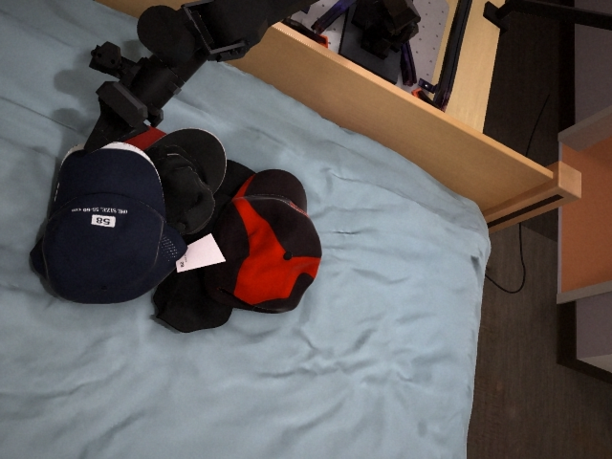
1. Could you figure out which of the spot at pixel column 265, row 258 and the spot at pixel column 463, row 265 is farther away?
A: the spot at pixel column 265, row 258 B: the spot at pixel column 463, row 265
B
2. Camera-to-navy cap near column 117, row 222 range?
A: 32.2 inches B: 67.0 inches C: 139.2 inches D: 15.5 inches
A
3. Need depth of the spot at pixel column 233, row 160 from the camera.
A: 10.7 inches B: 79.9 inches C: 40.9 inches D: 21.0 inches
C
